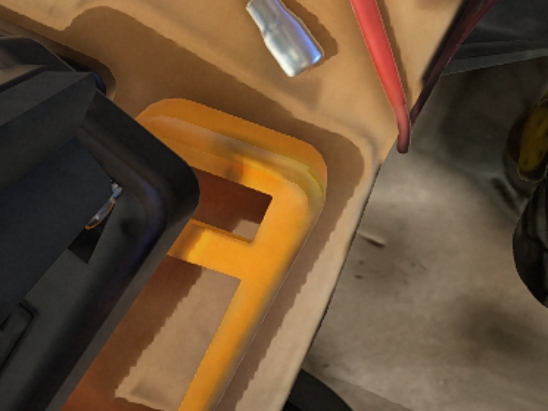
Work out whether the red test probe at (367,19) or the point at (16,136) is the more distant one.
The red test probe at (367,19)
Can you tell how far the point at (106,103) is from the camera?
Approx. 8.3 in
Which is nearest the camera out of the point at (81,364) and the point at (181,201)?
The point at (181,201)
